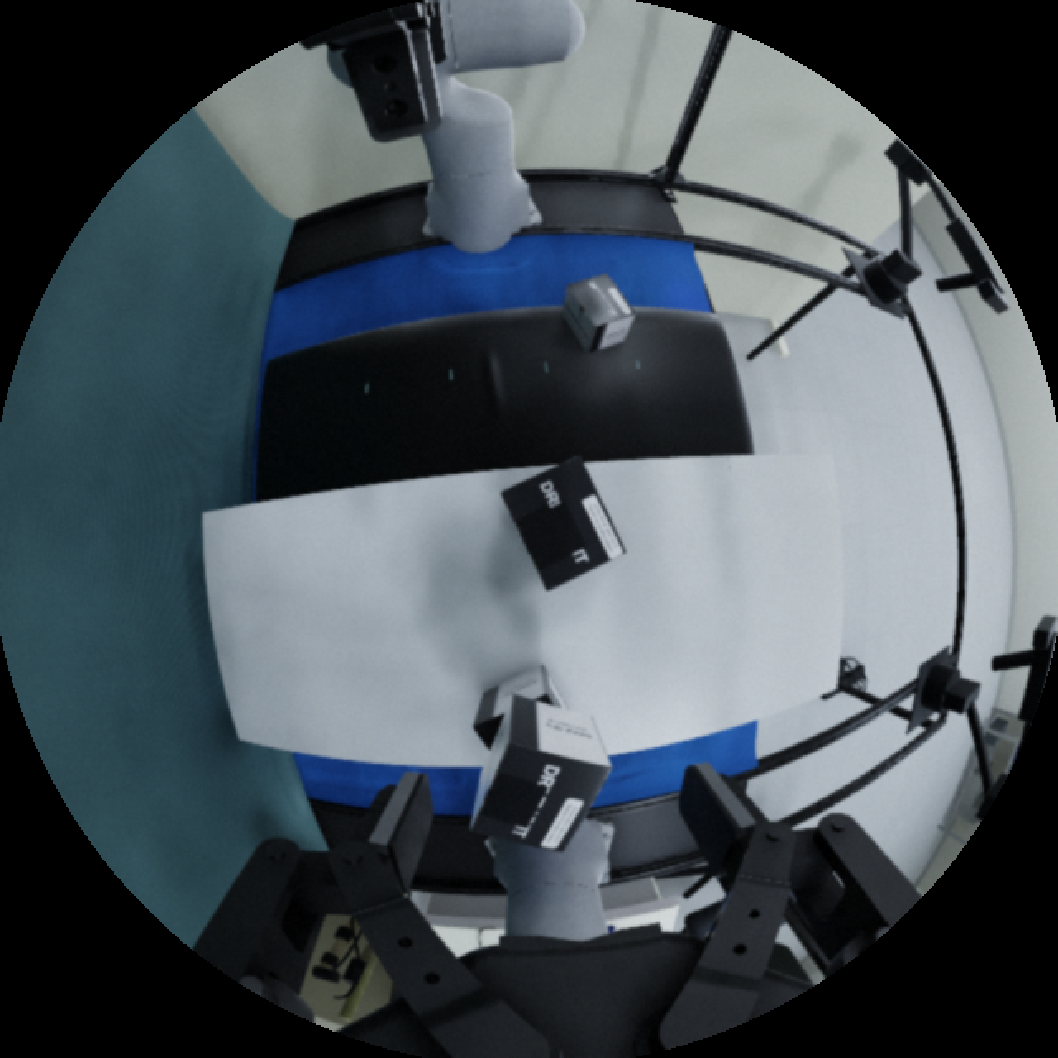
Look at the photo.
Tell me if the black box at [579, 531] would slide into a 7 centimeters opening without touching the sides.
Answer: yes
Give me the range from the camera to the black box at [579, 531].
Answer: 7.5 inches
